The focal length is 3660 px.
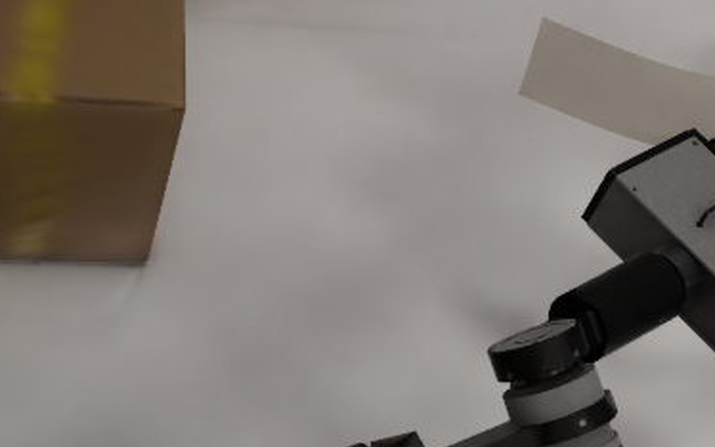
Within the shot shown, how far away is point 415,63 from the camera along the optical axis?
2.50m

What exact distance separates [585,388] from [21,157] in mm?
428

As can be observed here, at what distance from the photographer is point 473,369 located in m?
2.38

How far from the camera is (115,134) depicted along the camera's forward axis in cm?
225.6

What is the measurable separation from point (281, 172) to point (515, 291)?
0.575 feet

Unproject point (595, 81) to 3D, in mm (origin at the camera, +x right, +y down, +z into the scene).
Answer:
(146, -88, 2257)

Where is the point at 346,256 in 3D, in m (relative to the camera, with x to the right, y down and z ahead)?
(-0.007, 0.022, 2.415)

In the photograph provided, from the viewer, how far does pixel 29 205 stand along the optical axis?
232.1cm

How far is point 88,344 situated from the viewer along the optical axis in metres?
2.35

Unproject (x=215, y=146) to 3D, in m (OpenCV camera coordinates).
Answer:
(-0.095, -0.052, 2.448)

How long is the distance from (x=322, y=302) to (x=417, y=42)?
0.22m

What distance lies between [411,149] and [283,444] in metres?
0.25

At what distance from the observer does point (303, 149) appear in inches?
96.68

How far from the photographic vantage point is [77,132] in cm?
225.5

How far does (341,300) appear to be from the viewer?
239.7 centimetres

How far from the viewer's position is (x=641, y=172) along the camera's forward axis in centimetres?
216.8
